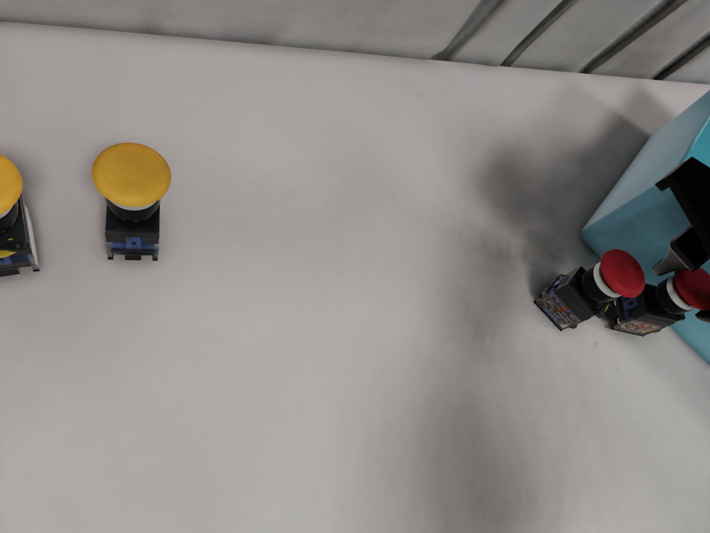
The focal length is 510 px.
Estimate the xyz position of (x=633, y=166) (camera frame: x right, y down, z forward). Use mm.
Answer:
(292, -104, 536)

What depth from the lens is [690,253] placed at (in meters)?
0.335

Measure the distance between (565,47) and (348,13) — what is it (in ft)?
0.864

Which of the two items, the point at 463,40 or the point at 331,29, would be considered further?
the point at 463,40

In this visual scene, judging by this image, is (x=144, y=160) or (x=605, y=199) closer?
(x=144, y=160)

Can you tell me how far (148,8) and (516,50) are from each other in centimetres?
37.2

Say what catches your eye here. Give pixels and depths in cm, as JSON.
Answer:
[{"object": "yellow button", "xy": [126, 166], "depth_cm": 26.3}, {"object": "red button", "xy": [572, 292], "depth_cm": 39.5}]

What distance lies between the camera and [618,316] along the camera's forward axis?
1.413ft

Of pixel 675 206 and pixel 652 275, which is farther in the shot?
pixel 652 275

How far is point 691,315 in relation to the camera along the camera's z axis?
45.1cm

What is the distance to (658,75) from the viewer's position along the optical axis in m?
0.677

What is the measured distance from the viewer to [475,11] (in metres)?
0.475

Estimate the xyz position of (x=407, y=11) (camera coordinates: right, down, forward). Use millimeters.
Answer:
(45, -214, 430)

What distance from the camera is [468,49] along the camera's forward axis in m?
0.510

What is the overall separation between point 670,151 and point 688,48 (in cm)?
26.7

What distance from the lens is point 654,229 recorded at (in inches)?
16.71

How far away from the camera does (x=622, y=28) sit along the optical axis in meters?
0.530

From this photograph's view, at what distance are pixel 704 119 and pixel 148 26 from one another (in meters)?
0.474
